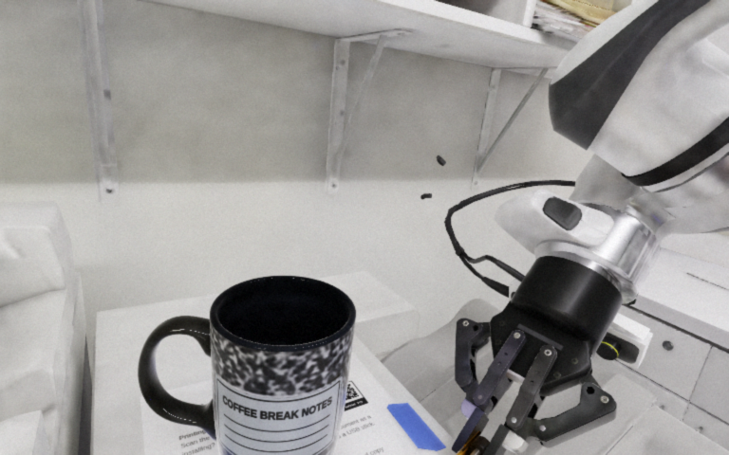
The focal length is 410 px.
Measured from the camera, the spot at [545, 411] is 18.4 inches away.
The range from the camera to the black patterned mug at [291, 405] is 8.7 inches.
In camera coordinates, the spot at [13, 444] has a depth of 9.4 inches.
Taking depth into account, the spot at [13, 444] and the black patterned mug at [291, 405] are 6.7 inches apart.
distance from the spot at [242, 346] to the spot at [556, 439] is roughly 9.2 inches
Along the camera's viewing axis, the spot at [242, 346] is 8.3 inches out.
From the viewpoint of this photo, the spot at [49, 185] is 23.3 inches away.
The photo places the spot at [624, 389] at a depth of 17.9 inches.
